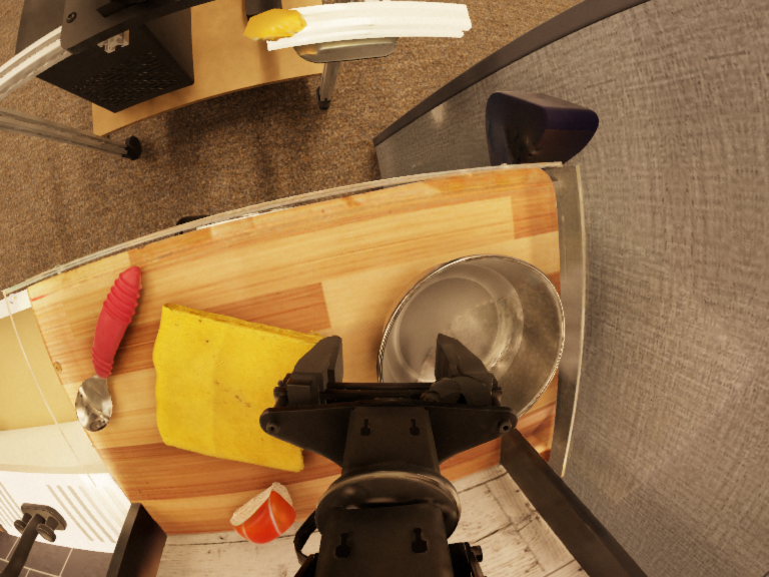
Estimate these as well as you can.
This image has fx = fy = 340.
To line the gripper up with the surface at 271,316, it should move 70 millimeters to the left and 19 millimeters up.
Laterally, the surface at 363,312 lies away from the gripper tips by 15 millimeters to the left.
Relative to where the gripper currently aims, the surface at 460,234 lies 46 millimeters to the right and 65 millimeters up.
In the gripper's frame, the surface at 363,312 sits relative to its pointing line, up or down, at 18 millimeters up.
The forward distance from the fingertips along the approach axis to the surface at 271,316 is 17 millimeters.
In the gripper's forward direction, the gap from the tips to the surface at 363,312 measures 30 millimeters.
